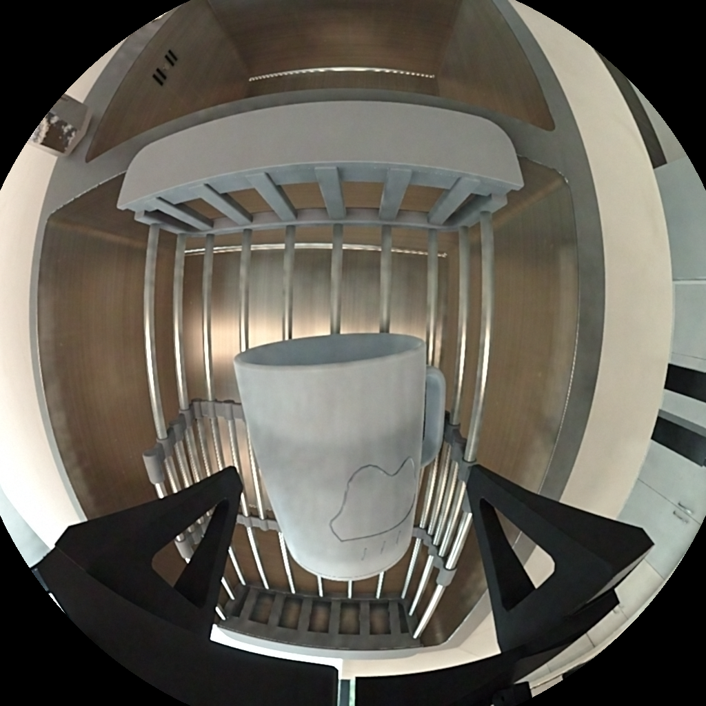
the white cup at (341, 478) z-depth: 84 mm.
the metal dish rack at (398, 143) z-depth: 81 mm.
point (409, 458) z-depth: 96 mm.
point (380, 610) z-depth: 191 mm.
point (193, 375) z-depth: 322 mm.
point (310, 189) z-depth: 153 mm.
